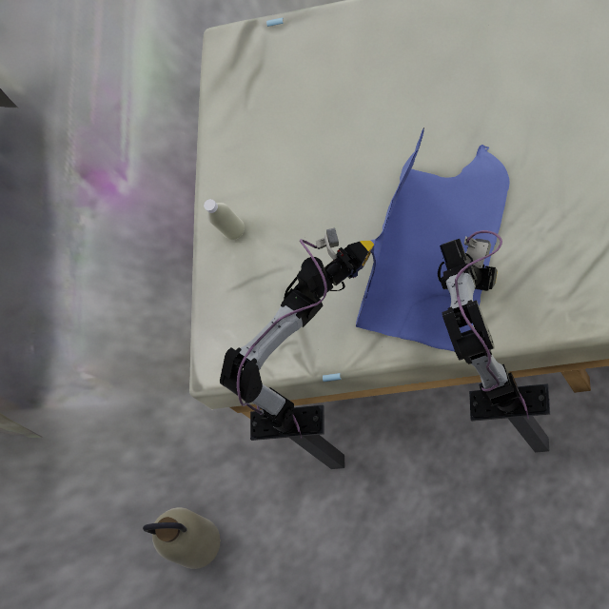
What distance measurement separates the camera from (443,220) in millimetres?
4483

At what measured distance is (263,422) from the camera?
4.45 m

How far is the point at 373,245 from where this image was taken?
4.18 metres

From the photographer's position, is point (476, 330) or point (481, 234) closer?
point (476, 330)

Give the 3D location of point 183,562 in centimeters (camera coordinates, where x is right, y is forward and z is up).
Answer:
(-36.0, 480.3, -76.7)

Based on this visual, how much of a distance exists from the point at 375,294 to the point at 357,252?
0.34m

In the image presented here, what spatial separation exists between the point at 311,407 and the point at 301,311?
0.42 metres

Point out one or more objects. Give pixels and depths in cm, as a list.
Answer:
- beige jug (201, 539): 476.7 cm
- bottle (217, 213): 453.2 cm

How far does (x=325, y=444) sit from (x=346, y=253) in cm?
78.5

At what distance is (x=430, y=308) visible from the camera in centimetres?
441.4

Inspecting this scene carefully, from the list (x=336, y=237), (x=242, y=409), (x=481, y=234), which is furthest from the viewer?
(x=242, y=409)

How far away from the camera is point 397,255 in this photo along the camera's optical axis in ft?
14.73

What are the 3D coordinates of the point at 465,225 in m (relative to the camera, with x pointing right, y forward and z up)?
(0.445, 4.458, 0.216)

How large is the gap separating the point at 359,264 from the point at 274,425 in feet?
1.76

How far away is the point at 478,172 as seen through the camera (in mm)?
4497

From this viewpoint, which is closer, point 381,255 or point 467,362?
point 467,362

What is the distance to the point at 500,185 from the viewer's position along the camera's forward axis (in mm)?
4464

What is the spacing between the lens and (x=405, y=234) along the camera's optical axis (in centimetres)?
450.0
